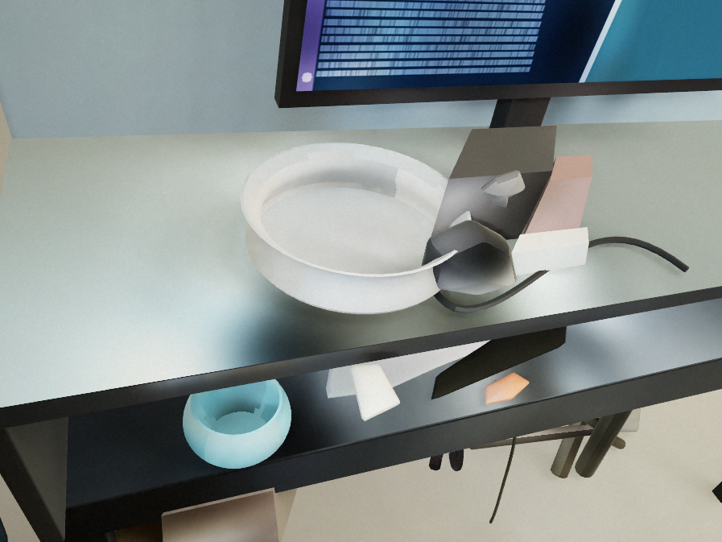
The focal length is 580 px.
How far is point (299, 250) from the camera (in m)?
0.562
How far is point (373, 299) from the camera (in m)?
0.489
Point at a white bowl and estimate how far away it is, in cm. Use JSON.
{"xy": [356, 205], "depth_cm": 62.8}
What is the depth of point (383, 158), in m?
0.609
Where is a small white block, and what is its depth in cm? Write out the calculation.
Pixel: (378, 397)
Edge pixels: (355, 394), (387, 379)
Size in pixels = √((387 − 355)² + (394 − 379)²) = 35 px
Physical size ≈ 2.8 cm
Distance = focal length × physical size / size in pixels = 580 × 2.8 / 35 = 46.4 cm
